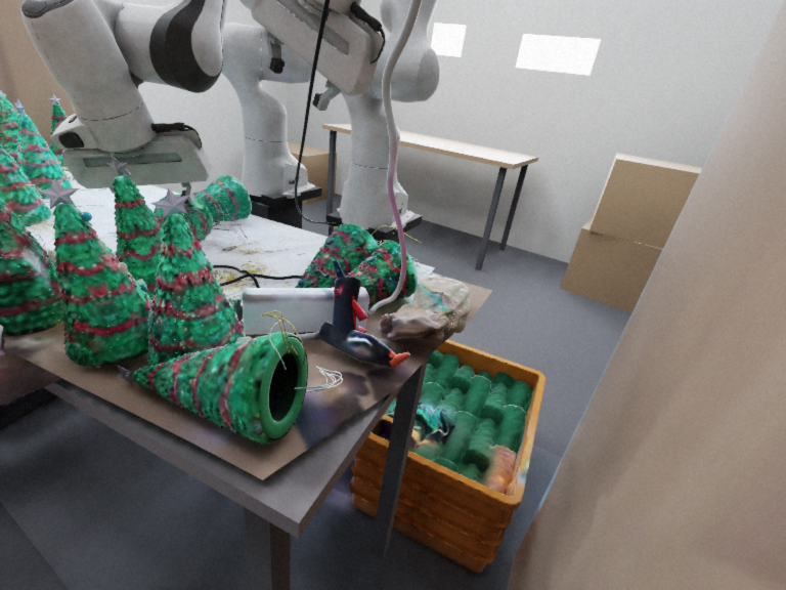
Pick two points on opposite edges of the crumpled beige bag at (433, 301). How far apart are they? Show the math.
Physical span: about 8.9 cm
Opposite edges: (413, 296), (468, 312)
Span in the image = sqrt((468 - 413)^2 + (312 - 296)^2) = 57 px
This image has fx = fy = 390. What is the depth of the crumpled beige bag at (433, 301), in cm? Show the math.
Depth = focal length * physical span / span in the image = 390 * 8.9 / 57 = 60.9 cm
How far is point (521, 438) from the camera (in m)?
1.093
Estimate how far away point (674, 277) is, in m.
0.520
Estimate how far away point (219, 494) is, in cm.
110.0
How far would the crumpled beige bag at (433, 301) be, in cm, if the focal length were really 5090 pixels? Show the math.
Depth = focal length * physical span / span in the image = 5090 * 8.9 / 57 = 794.8 cm
